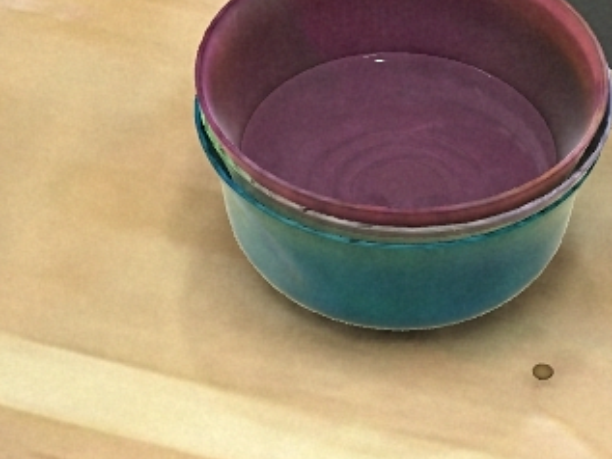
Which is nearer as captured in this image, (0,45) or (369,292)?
(369,292)

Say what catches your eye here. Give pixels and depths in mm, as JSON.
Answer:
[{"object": "purple bowl", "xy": [307, 70], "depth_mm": 997}, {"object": "stacked bowls", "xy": [259, 193], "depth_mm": 924}]

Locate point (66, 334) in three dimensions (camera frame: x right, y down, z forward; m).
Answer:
(-0.070, 0.031, 0.958)

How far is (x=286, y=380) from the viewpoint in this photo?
94.6cm

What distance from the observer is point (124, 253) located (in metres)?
0.983

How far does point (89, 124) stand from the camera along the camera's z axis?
1026 mm

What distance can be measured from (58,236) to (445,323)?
12.4 centimetres

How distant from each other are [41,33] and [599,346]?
0.727ft

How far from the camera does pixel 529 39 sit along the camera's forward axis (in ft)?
3.227

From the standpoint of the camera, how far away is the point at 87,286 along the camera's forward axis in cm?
97.3

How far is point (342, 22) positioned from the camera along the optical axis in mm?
996

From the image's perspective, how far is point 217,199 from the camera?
1.001 metres

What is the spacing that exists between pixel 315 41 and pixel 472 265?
10.5 centimetres

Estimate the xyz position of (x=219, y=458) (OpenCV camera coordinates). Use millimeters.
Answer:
(-25, 65, 924)

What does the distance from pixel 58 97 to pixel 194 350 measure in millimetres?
120

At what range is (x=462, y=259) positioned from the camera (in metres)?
0.924

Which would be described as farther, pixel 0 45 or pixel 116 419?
pixel 0 45
